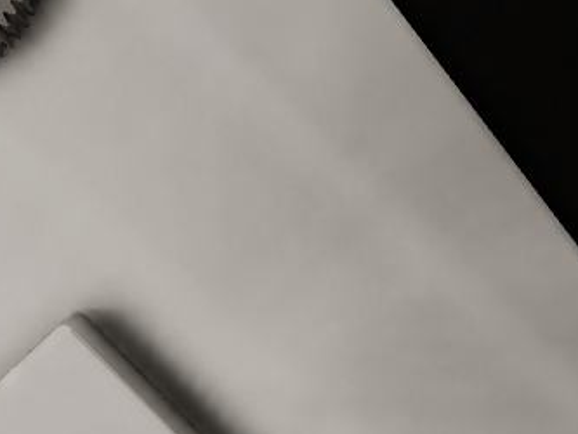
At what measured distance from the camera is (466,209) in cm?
15.6

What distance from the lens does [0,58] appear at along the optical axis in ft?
0.443

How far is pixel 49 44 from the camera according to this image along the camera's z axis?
13.7 centimetres

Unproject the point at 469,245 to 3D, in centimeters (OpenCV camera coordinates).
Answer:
(4.6, 1.0, 15.6)

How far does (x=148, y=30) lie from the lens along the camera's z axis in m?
0.141

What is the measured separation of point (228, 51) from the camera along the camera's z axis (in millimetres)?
144

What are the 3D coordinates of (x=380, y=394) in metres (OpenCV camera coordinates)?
(0.025, 0.051, 0.153)

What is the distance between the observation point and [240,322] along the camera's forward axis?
14.6 cm

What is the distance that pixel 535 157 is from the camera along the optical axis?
0.165 m

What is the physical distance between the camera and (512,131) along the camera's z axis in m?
0.164

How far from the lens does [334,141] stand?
0.149m
